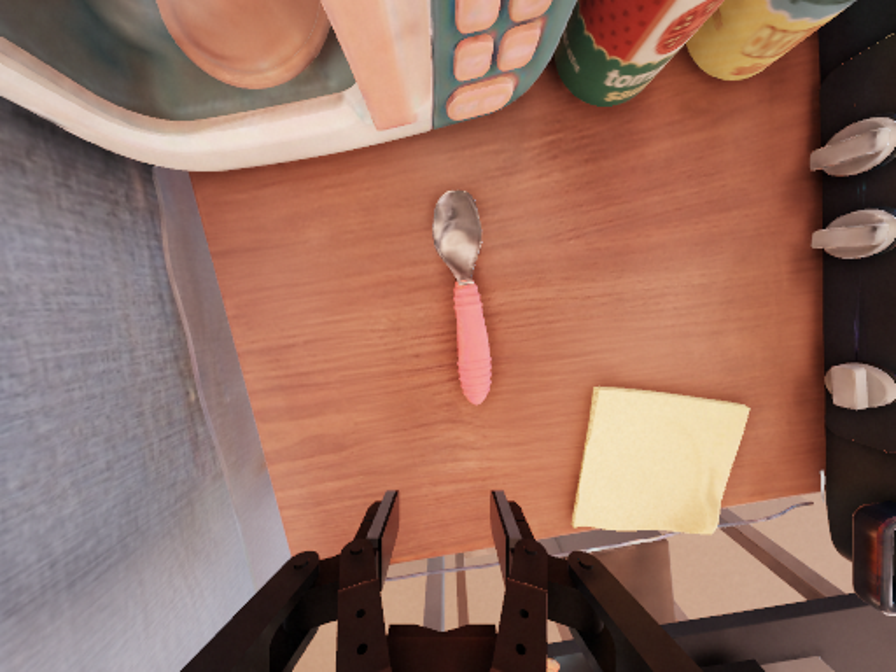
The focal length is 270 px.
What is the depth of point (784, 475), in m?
0.196
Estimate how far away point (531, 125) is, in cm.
16.8
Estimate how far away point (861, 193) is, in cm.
15.4
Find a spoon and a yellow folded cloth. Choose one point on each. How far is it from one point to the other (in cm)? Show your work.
Spoon: at (461, 216), depth ≈ 17.1 cm
Yellow folded cloth: at (678, 483), depth ≈ 18.8 cm
Difference across the image ≈ 23.7 cm
Depth difference = 18.8 - 17.1 = 1.7 cm
Straight-line distance = sqrt(difference across the image^2 + depth difference^2) = sqrt(23.7^2 + 1.7^2) = 23.8 cm
